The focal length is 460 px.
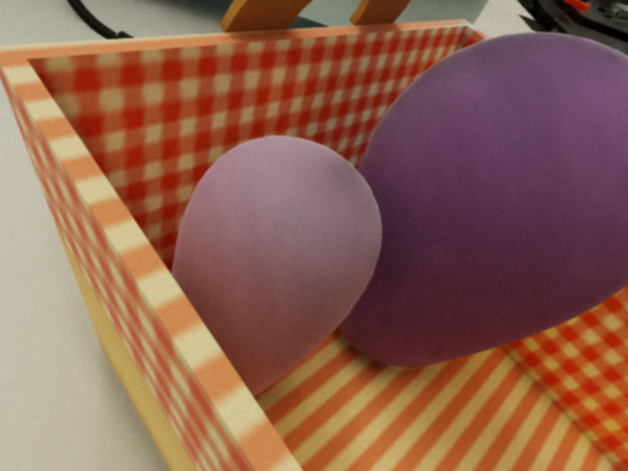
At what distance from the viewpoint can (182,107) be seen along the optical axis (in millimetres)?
119

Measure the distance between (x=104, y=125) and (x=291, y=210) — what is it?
2.16 inches

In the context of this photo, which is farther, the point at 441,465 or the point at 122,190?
the point at 441,465

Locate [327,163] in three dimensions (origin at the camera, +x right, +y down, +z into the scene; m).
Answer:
(0.003, -0.014, 0.090)

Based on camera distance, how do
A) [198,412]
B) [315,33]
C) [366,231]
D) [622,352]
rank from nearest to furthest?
[198,412]
[366,231]
[315,33]
[622,352]

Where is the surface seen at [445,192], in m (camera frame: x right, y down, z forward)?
(0.031, -0.010, 0.111)

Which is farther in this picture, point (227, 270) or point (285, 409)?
point (285, 409)

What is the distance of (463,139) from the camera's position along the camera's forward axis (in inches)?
4.27

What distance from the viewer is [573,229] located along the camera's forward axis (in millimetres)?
103

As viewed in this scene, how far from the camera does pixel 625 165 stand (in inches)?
3.97

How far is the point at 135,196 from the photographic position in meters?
0.123

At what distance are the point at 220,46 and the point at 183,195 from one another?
0.044 m

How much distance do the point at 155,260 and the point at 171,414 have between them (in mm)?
39

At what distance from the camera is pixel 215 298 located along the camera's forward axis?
9.0 centimetres

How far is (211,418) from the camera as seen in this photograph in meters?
0.063

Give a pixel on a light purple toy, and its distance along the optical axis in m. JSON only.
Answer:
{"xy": [304, 206], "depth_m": 0.083}

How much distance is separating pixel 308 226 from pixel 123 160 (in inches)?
2.35

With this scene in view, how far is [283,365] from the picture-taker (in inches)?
4.23
